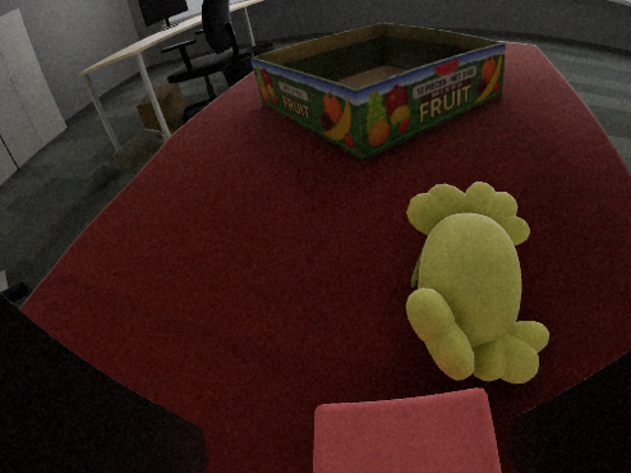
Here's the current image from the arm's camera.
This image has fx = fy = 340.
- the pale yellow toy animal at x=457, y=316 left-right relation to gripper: right
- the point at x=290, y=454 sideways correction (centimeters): 3 left
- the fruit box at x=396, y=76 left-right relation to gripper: right
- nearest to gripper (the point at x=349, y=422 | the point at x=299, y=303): point at x=349, y=422
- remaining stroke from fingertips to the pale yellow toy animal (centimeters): 8
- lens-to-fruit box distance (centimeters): 30
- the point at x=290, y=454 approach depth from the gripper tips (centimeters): 8
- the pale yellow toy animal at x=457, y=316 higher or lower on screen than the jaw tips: higher
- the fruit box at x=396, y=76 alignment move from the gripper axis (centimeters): 5 right and 19 up
